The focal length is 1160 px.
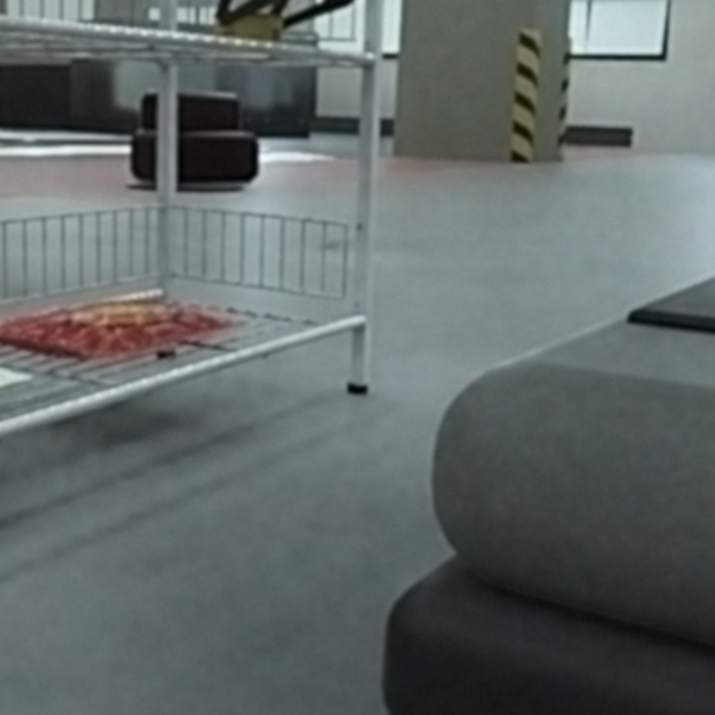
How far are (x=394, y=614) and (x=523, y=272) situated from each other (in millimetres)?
1748

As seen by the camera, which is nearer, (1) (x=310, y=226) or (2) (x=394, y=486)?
(2) (x=394, y=486)

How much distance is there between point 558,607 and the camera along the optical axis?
16.93 inches

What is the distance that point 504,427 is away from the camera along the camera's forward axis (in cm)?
41.6

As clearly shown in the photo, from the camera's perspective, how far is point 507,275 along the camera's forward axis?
6.901 feet

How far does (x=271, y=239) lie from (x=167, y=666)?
1971 millimetres

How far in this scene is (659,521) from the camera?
0.39 metres

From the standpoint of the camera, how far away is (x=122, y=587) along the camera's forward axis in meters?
0.69

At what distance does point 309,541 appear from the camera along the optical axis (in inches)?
30.61

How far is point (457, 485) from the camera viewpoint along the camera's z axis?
0.43 metres

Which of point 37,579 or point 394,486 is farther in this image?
point 394,486

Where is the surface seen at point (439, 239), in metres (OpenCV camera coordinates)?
(0.184, -0.270, 2.660)

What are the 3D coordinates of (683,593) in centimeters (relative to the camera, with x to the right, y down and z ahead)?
(10.5, 7.6, 39.0)

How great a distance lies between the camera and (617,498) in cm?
39.4

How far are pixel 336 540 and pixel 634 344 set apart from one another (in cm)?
35.4

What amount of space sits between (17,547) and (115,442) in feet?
0.80
